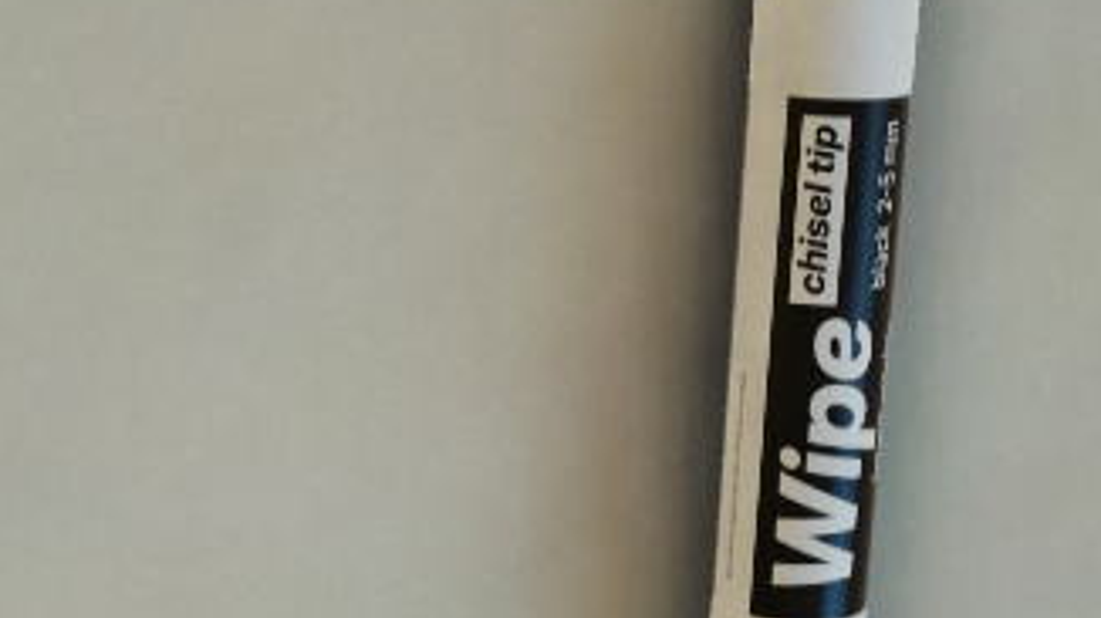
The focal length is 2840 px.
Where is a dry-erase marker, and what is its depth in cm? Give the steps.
Pixel: (832, 271)
Endpoints: (733, 300), (891, 313)
Apparent size = √((891 − 733)² + (313 − 300)²) = 159 px
True size ≈ 1.8 cm
Distance = focal length × true size ÷ apparent size = 2840 × 1.8 ÷ 159 = 32.2 cm
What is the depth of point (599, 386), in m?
0.354
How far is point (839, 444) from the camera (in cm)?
33.6
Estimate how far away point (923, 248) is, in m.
0.349
